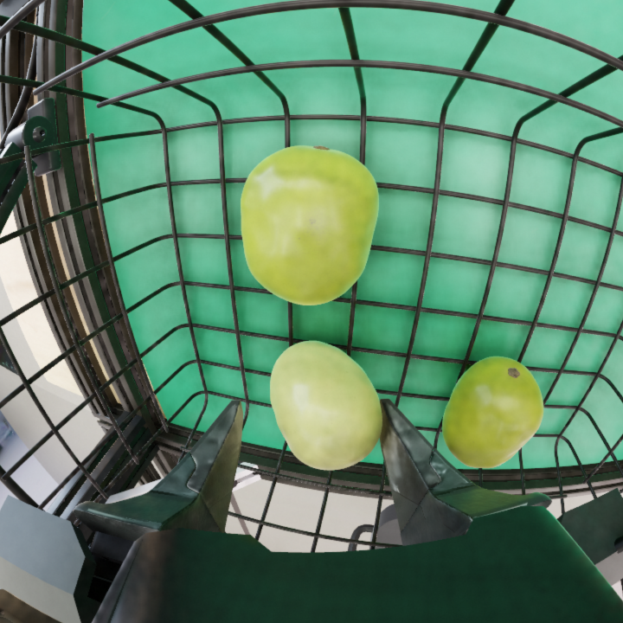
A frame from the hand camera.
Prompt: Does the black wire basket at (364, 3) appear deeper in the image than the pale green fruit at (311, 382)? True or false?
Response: false

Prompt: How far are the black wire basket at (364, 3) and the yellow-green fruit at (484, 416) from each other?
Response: They're about 13.1 cm apart.

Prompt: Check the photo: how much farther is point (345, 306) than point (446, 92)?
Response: My estimate is 5.3 cm.

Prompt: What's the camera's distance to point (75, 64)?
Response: Looks like 10.3 cm.

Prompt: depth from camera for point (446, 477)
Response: Roughly 8.6 cm from the viewpoint.

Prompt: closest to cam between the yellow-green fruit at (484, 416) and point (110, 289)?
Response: The nearer one is the yellow-green fruit at (484, 416).

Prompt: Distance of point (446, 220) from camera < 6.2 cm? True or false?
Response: false

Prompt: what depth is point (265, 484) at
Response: 168.0 cm.

